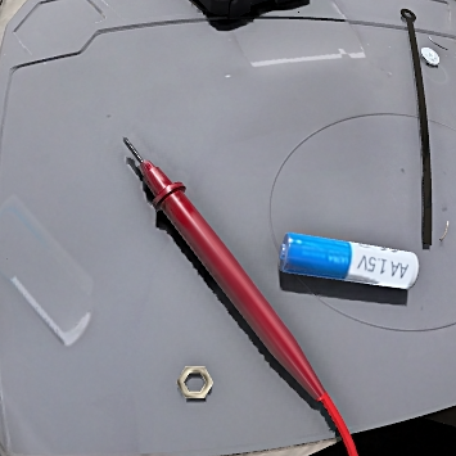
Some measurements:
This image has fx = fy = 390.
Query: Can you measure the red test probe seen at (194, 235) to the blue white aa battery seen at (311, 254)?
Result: Roughly 0.039 meters
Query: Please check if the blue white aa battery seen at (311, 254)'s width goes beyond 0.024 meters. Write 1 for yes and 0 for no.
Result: 0
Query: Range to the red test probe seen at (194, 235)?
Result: Roughly 0.126 meters
